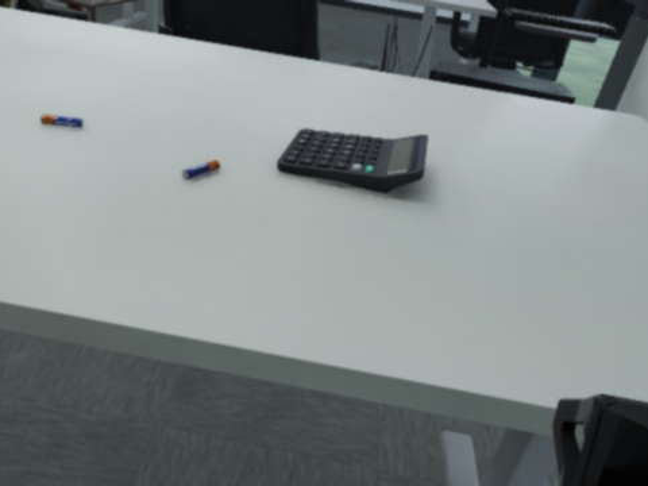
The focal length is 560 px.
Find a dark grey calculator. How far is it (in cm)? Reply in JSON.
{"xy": [388, 164], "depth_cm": 60.5}
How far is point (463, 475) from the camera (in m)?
1.22
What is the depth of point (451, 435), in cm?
131.6
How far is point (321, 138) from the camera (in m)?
0.66
